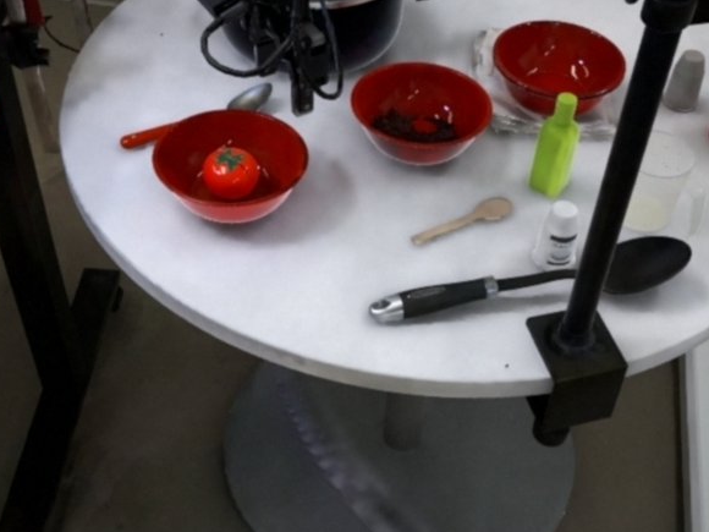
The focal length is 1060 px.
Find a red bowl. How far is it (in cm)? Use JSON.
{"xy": [566, 66], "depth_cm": 135.9}
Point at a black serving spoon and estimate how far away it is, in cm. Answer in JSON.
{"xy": [407, 299], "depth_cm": 104.5}
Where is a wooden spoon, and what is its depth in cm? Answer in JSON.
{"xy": [499, 203], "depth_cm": 118.5}
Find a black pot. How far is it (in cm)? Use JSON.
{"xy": [360, 40], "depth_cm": 129.6}
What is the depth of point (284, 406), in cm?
186.2
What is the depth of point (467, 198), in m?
1.192
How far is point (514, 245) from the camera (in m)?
1.145
